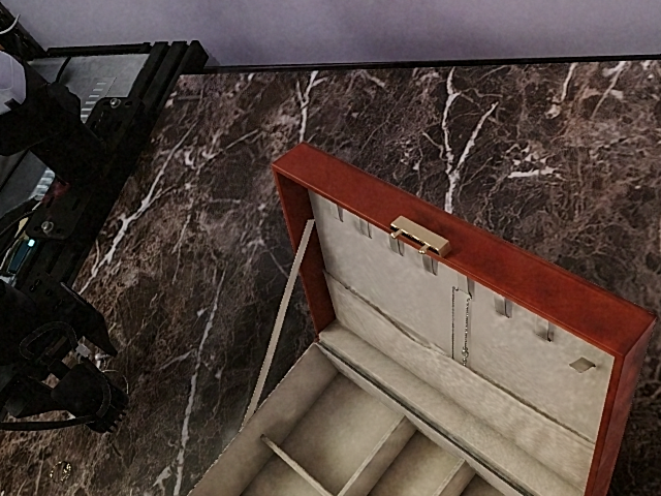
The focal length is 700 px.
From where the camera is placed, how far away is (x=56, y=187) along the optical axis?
80.7cm

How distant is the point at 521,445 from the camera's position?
445 mm

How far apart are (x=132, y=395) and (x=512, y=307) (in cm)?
41.3

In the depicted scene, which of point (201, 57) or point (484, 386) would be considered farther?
point (201, 57)

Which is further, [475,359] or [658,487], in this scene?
[658,487]

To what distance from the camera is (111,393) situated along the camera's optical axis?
0.539m

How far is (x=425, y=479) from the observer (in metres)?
0.514

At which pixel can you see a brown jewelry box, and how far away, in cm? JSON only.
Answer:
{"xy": [378, 240], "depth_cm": 42.9}

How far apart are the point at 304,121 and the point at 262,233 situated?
142 millimetres

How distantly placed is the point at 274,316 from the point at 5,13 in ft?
2.115

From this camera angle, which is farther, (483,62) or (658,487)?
(483,62)

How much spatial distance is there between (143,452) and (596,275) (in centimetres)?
41.2

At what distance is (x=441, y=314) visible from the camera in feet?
1.401

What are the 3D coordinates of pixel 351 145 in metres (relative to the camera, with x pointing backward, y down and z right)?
(-0.719, -0.105, 0.022)

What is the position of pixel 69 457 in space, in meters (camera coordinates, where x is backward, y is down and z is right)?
(-0.642, 0.191, -0.239)

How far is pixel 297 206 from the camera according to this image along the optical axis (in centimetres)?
45.7

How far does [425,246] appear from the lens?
35.3 cm

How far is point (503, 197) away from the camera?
0.622 meters
